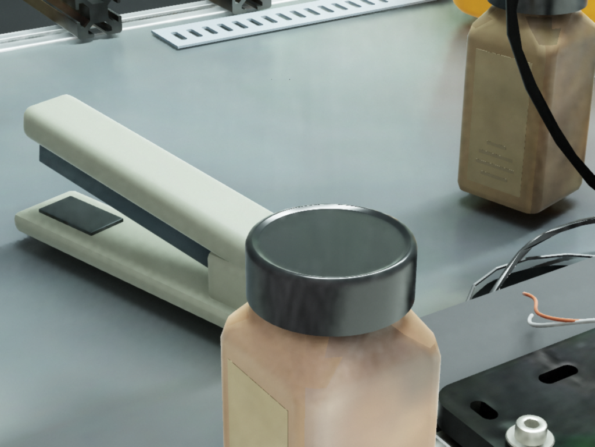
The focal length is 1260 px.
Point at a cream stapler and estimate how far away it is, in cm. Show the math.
Location: (185, 230)
Opposite edges: (105, 271), (163, 149)
Span in the image = √((163 - 105)² + (271 - 149)²) = 135 px
Actual span ≈ 5.5 cm
Depth = focal length · actual span / span in the image = 1260 · 5.5 / 135 = 51.3 cm
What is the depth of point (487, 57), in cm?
54.2
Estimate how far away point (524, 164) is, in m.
0.55
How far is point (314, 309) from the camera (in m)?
0.30
